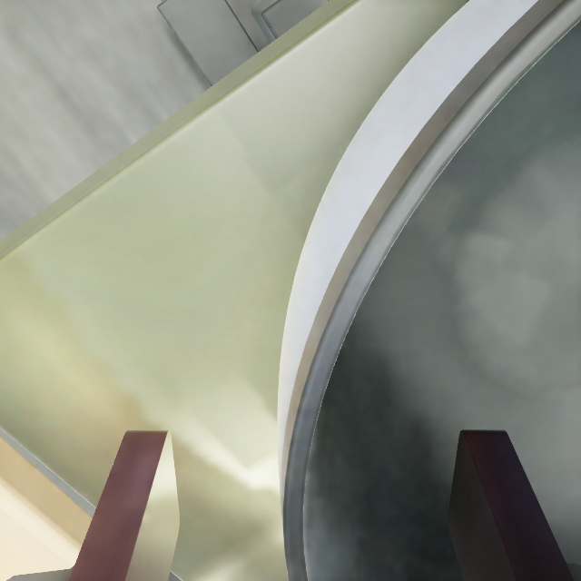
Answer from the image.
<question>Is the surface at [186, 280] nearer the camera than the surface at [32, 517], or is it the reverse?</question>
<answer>Going with the surface at [186, 280].</answer>
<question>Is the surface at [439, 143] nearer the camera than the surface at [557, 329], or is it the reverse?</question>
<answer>Going with the surface at [439, 143].</answer>
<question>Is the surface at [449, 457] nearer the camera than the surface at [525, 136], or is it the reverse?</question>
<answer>Going with the surface at [525, 136].</answer>
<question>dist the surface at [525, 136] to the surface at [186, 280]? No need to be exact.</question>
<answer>Estimated: 8 cm.</answer>
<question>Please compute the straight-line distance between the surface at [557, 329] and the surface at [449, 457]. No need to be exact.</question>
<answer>4 cm</answer>
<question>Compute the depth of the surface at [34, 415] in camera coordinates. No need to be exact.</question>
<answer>It's 16 cm away.</answer>
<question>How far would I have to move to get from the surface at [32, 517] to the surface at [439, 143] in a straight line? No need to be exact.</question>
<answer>Around 18 cm.</answer>
